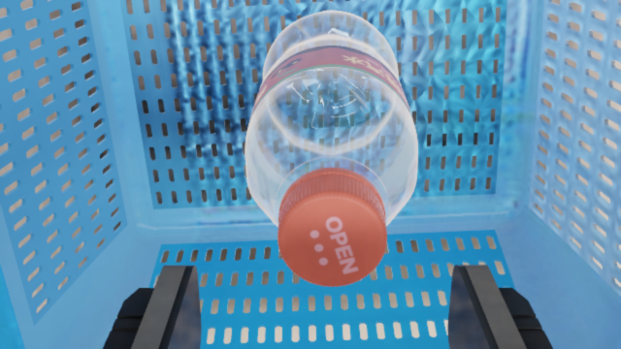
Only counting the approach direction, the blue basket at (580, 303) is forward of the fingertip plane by 12.4 centimeters.
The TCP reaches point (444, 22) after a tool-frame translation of 5.8 centimeters to the right, 2.6 centimeters up and 18.8 centimeters forward.
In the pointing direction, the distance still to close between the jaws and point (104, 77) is 18.7 centimeters.
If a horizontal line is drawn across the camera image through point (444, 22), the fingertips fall below it.
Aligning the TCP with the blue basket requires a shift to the right.
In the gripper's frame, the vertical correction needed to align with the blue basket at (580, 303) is 8.3 centimeters down.
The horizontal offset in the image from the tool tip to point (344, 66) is 0.8 centimeters to the right.
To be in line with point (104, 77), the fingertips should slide 10.0 centimeters to the left.
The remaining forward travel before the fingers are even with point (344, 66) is 8.8 centimeters.
